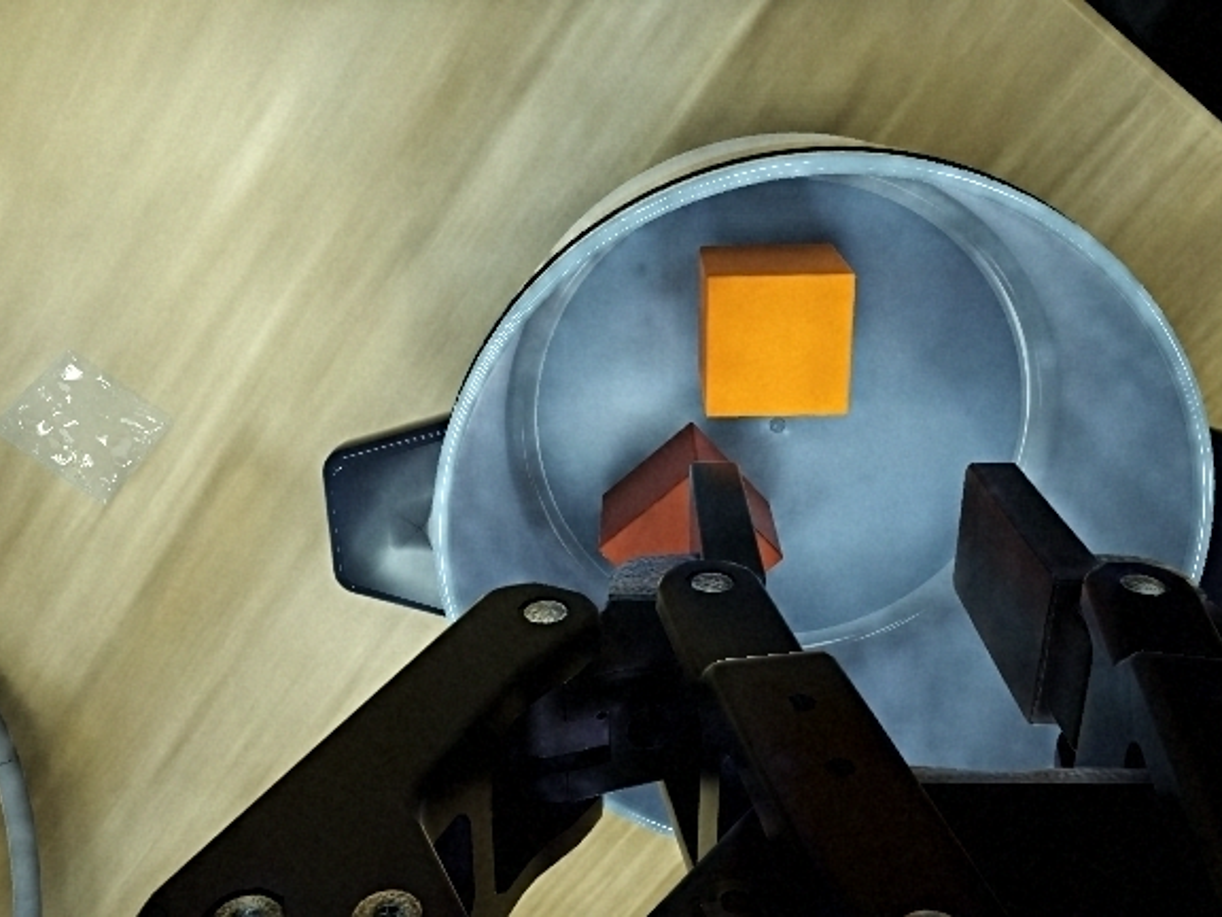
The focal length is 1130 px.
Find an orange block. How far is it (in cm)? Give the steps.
Pixel: (800, 325)
Opposite edges: (697, 330), (852, 330)
Size in pixels = 852 - 697 = 155 px
Physical size ≈ 2.8 cm
Distance = focal length * physical size / size in pixels = 1130 * 2.8 / 155 = 20.4 cm
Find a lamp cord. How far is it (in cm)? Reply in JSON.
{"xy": [20, 845], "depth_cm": 26.5}
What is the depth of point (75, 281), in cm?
22.8
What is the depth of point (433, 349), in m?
0.232
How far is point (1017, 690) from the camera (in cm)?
14.6
